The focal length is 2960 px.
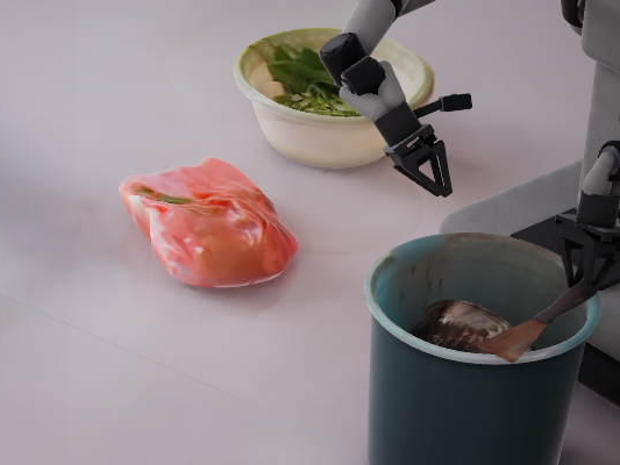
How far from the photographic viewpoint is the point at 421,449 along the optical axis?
4.314m

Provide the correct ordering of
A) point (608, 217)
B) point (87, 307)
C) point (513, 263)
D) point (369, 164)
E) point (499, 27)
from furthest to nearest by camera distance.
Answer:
point (499, 27) > point (369, 164) > point (87, 307) > point (513, 263) > point (608, 217)

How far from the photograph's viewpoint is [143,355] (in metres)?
4.696

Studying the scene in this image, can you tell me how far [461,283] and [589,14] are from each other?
45.8cm

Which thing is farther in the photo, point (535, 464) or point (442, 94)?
point (442, 94)

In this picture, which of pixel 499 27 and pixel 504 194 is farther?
pixel 499 27

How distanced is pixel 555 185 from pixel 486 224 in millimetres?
186

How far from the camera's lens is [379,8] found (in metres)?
4.394

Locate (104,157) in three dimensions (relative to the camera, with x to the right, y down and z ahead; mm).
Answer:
(-364, -133, 5237)

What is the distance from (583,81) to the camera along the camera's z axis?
561.4cm

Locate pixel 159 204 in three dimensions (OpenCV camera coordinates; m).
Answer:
(-0.249, -0.047, 4.907)

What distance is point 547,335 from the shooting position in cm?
447.9

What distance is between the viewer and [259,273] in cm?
487.2

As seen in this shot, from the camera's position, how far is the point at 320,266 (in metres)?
4.965

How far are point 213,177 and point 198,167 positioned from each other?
0.036 meters

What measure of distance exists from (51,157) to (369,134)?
56.2 centimetres

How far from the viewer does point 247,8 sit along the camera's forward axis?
5.785 metres
